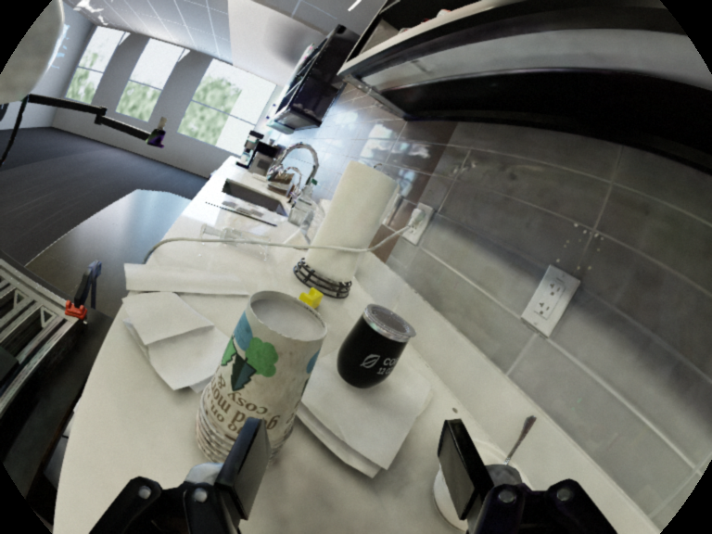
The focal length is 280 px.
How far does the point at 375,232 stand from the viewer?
2.329ft

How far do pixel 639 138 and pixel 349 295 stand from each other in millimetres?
794

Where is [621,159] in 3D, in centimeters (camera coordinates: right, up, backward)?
(49.4, 19.9, -32.2)

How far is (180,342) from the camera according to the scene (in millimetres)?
296

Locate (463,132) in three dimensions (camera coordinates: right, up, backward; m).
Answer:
(0.314, 0.395, -0.711)

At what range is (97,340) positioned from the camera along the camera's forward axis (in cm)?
29.7

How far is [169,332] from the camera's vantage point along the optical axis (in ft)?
0.932

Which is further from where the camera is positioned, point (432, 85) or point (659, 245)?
point (432, 85)

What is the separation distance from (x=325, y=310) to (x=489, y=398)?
39.2cm

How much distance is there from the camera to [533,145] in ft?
1.656

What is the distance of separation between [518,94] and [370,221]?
472 mm

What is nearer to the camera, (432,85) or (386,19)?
(432,85)

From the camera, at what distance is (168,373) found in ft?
0.799

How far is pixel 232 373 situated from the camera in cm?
17.3

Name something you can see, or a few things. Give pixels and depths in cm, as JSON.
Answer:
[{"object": "cup", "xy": [286, 330], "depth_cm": 19.1}, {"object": "white paper towel roll", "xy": [349, 203], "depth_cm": 64.2}, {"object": "clear lid", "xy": [391, 326], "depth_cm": 38.9}, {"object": "black tumbler", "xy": [379, 350], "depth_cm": 36.6}]

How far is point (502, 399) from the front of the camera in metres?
0.422

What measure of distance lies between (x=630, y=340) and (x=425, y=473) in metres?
0.367

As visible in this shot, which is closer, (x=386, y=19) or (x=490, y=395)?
(x=490, y=395)
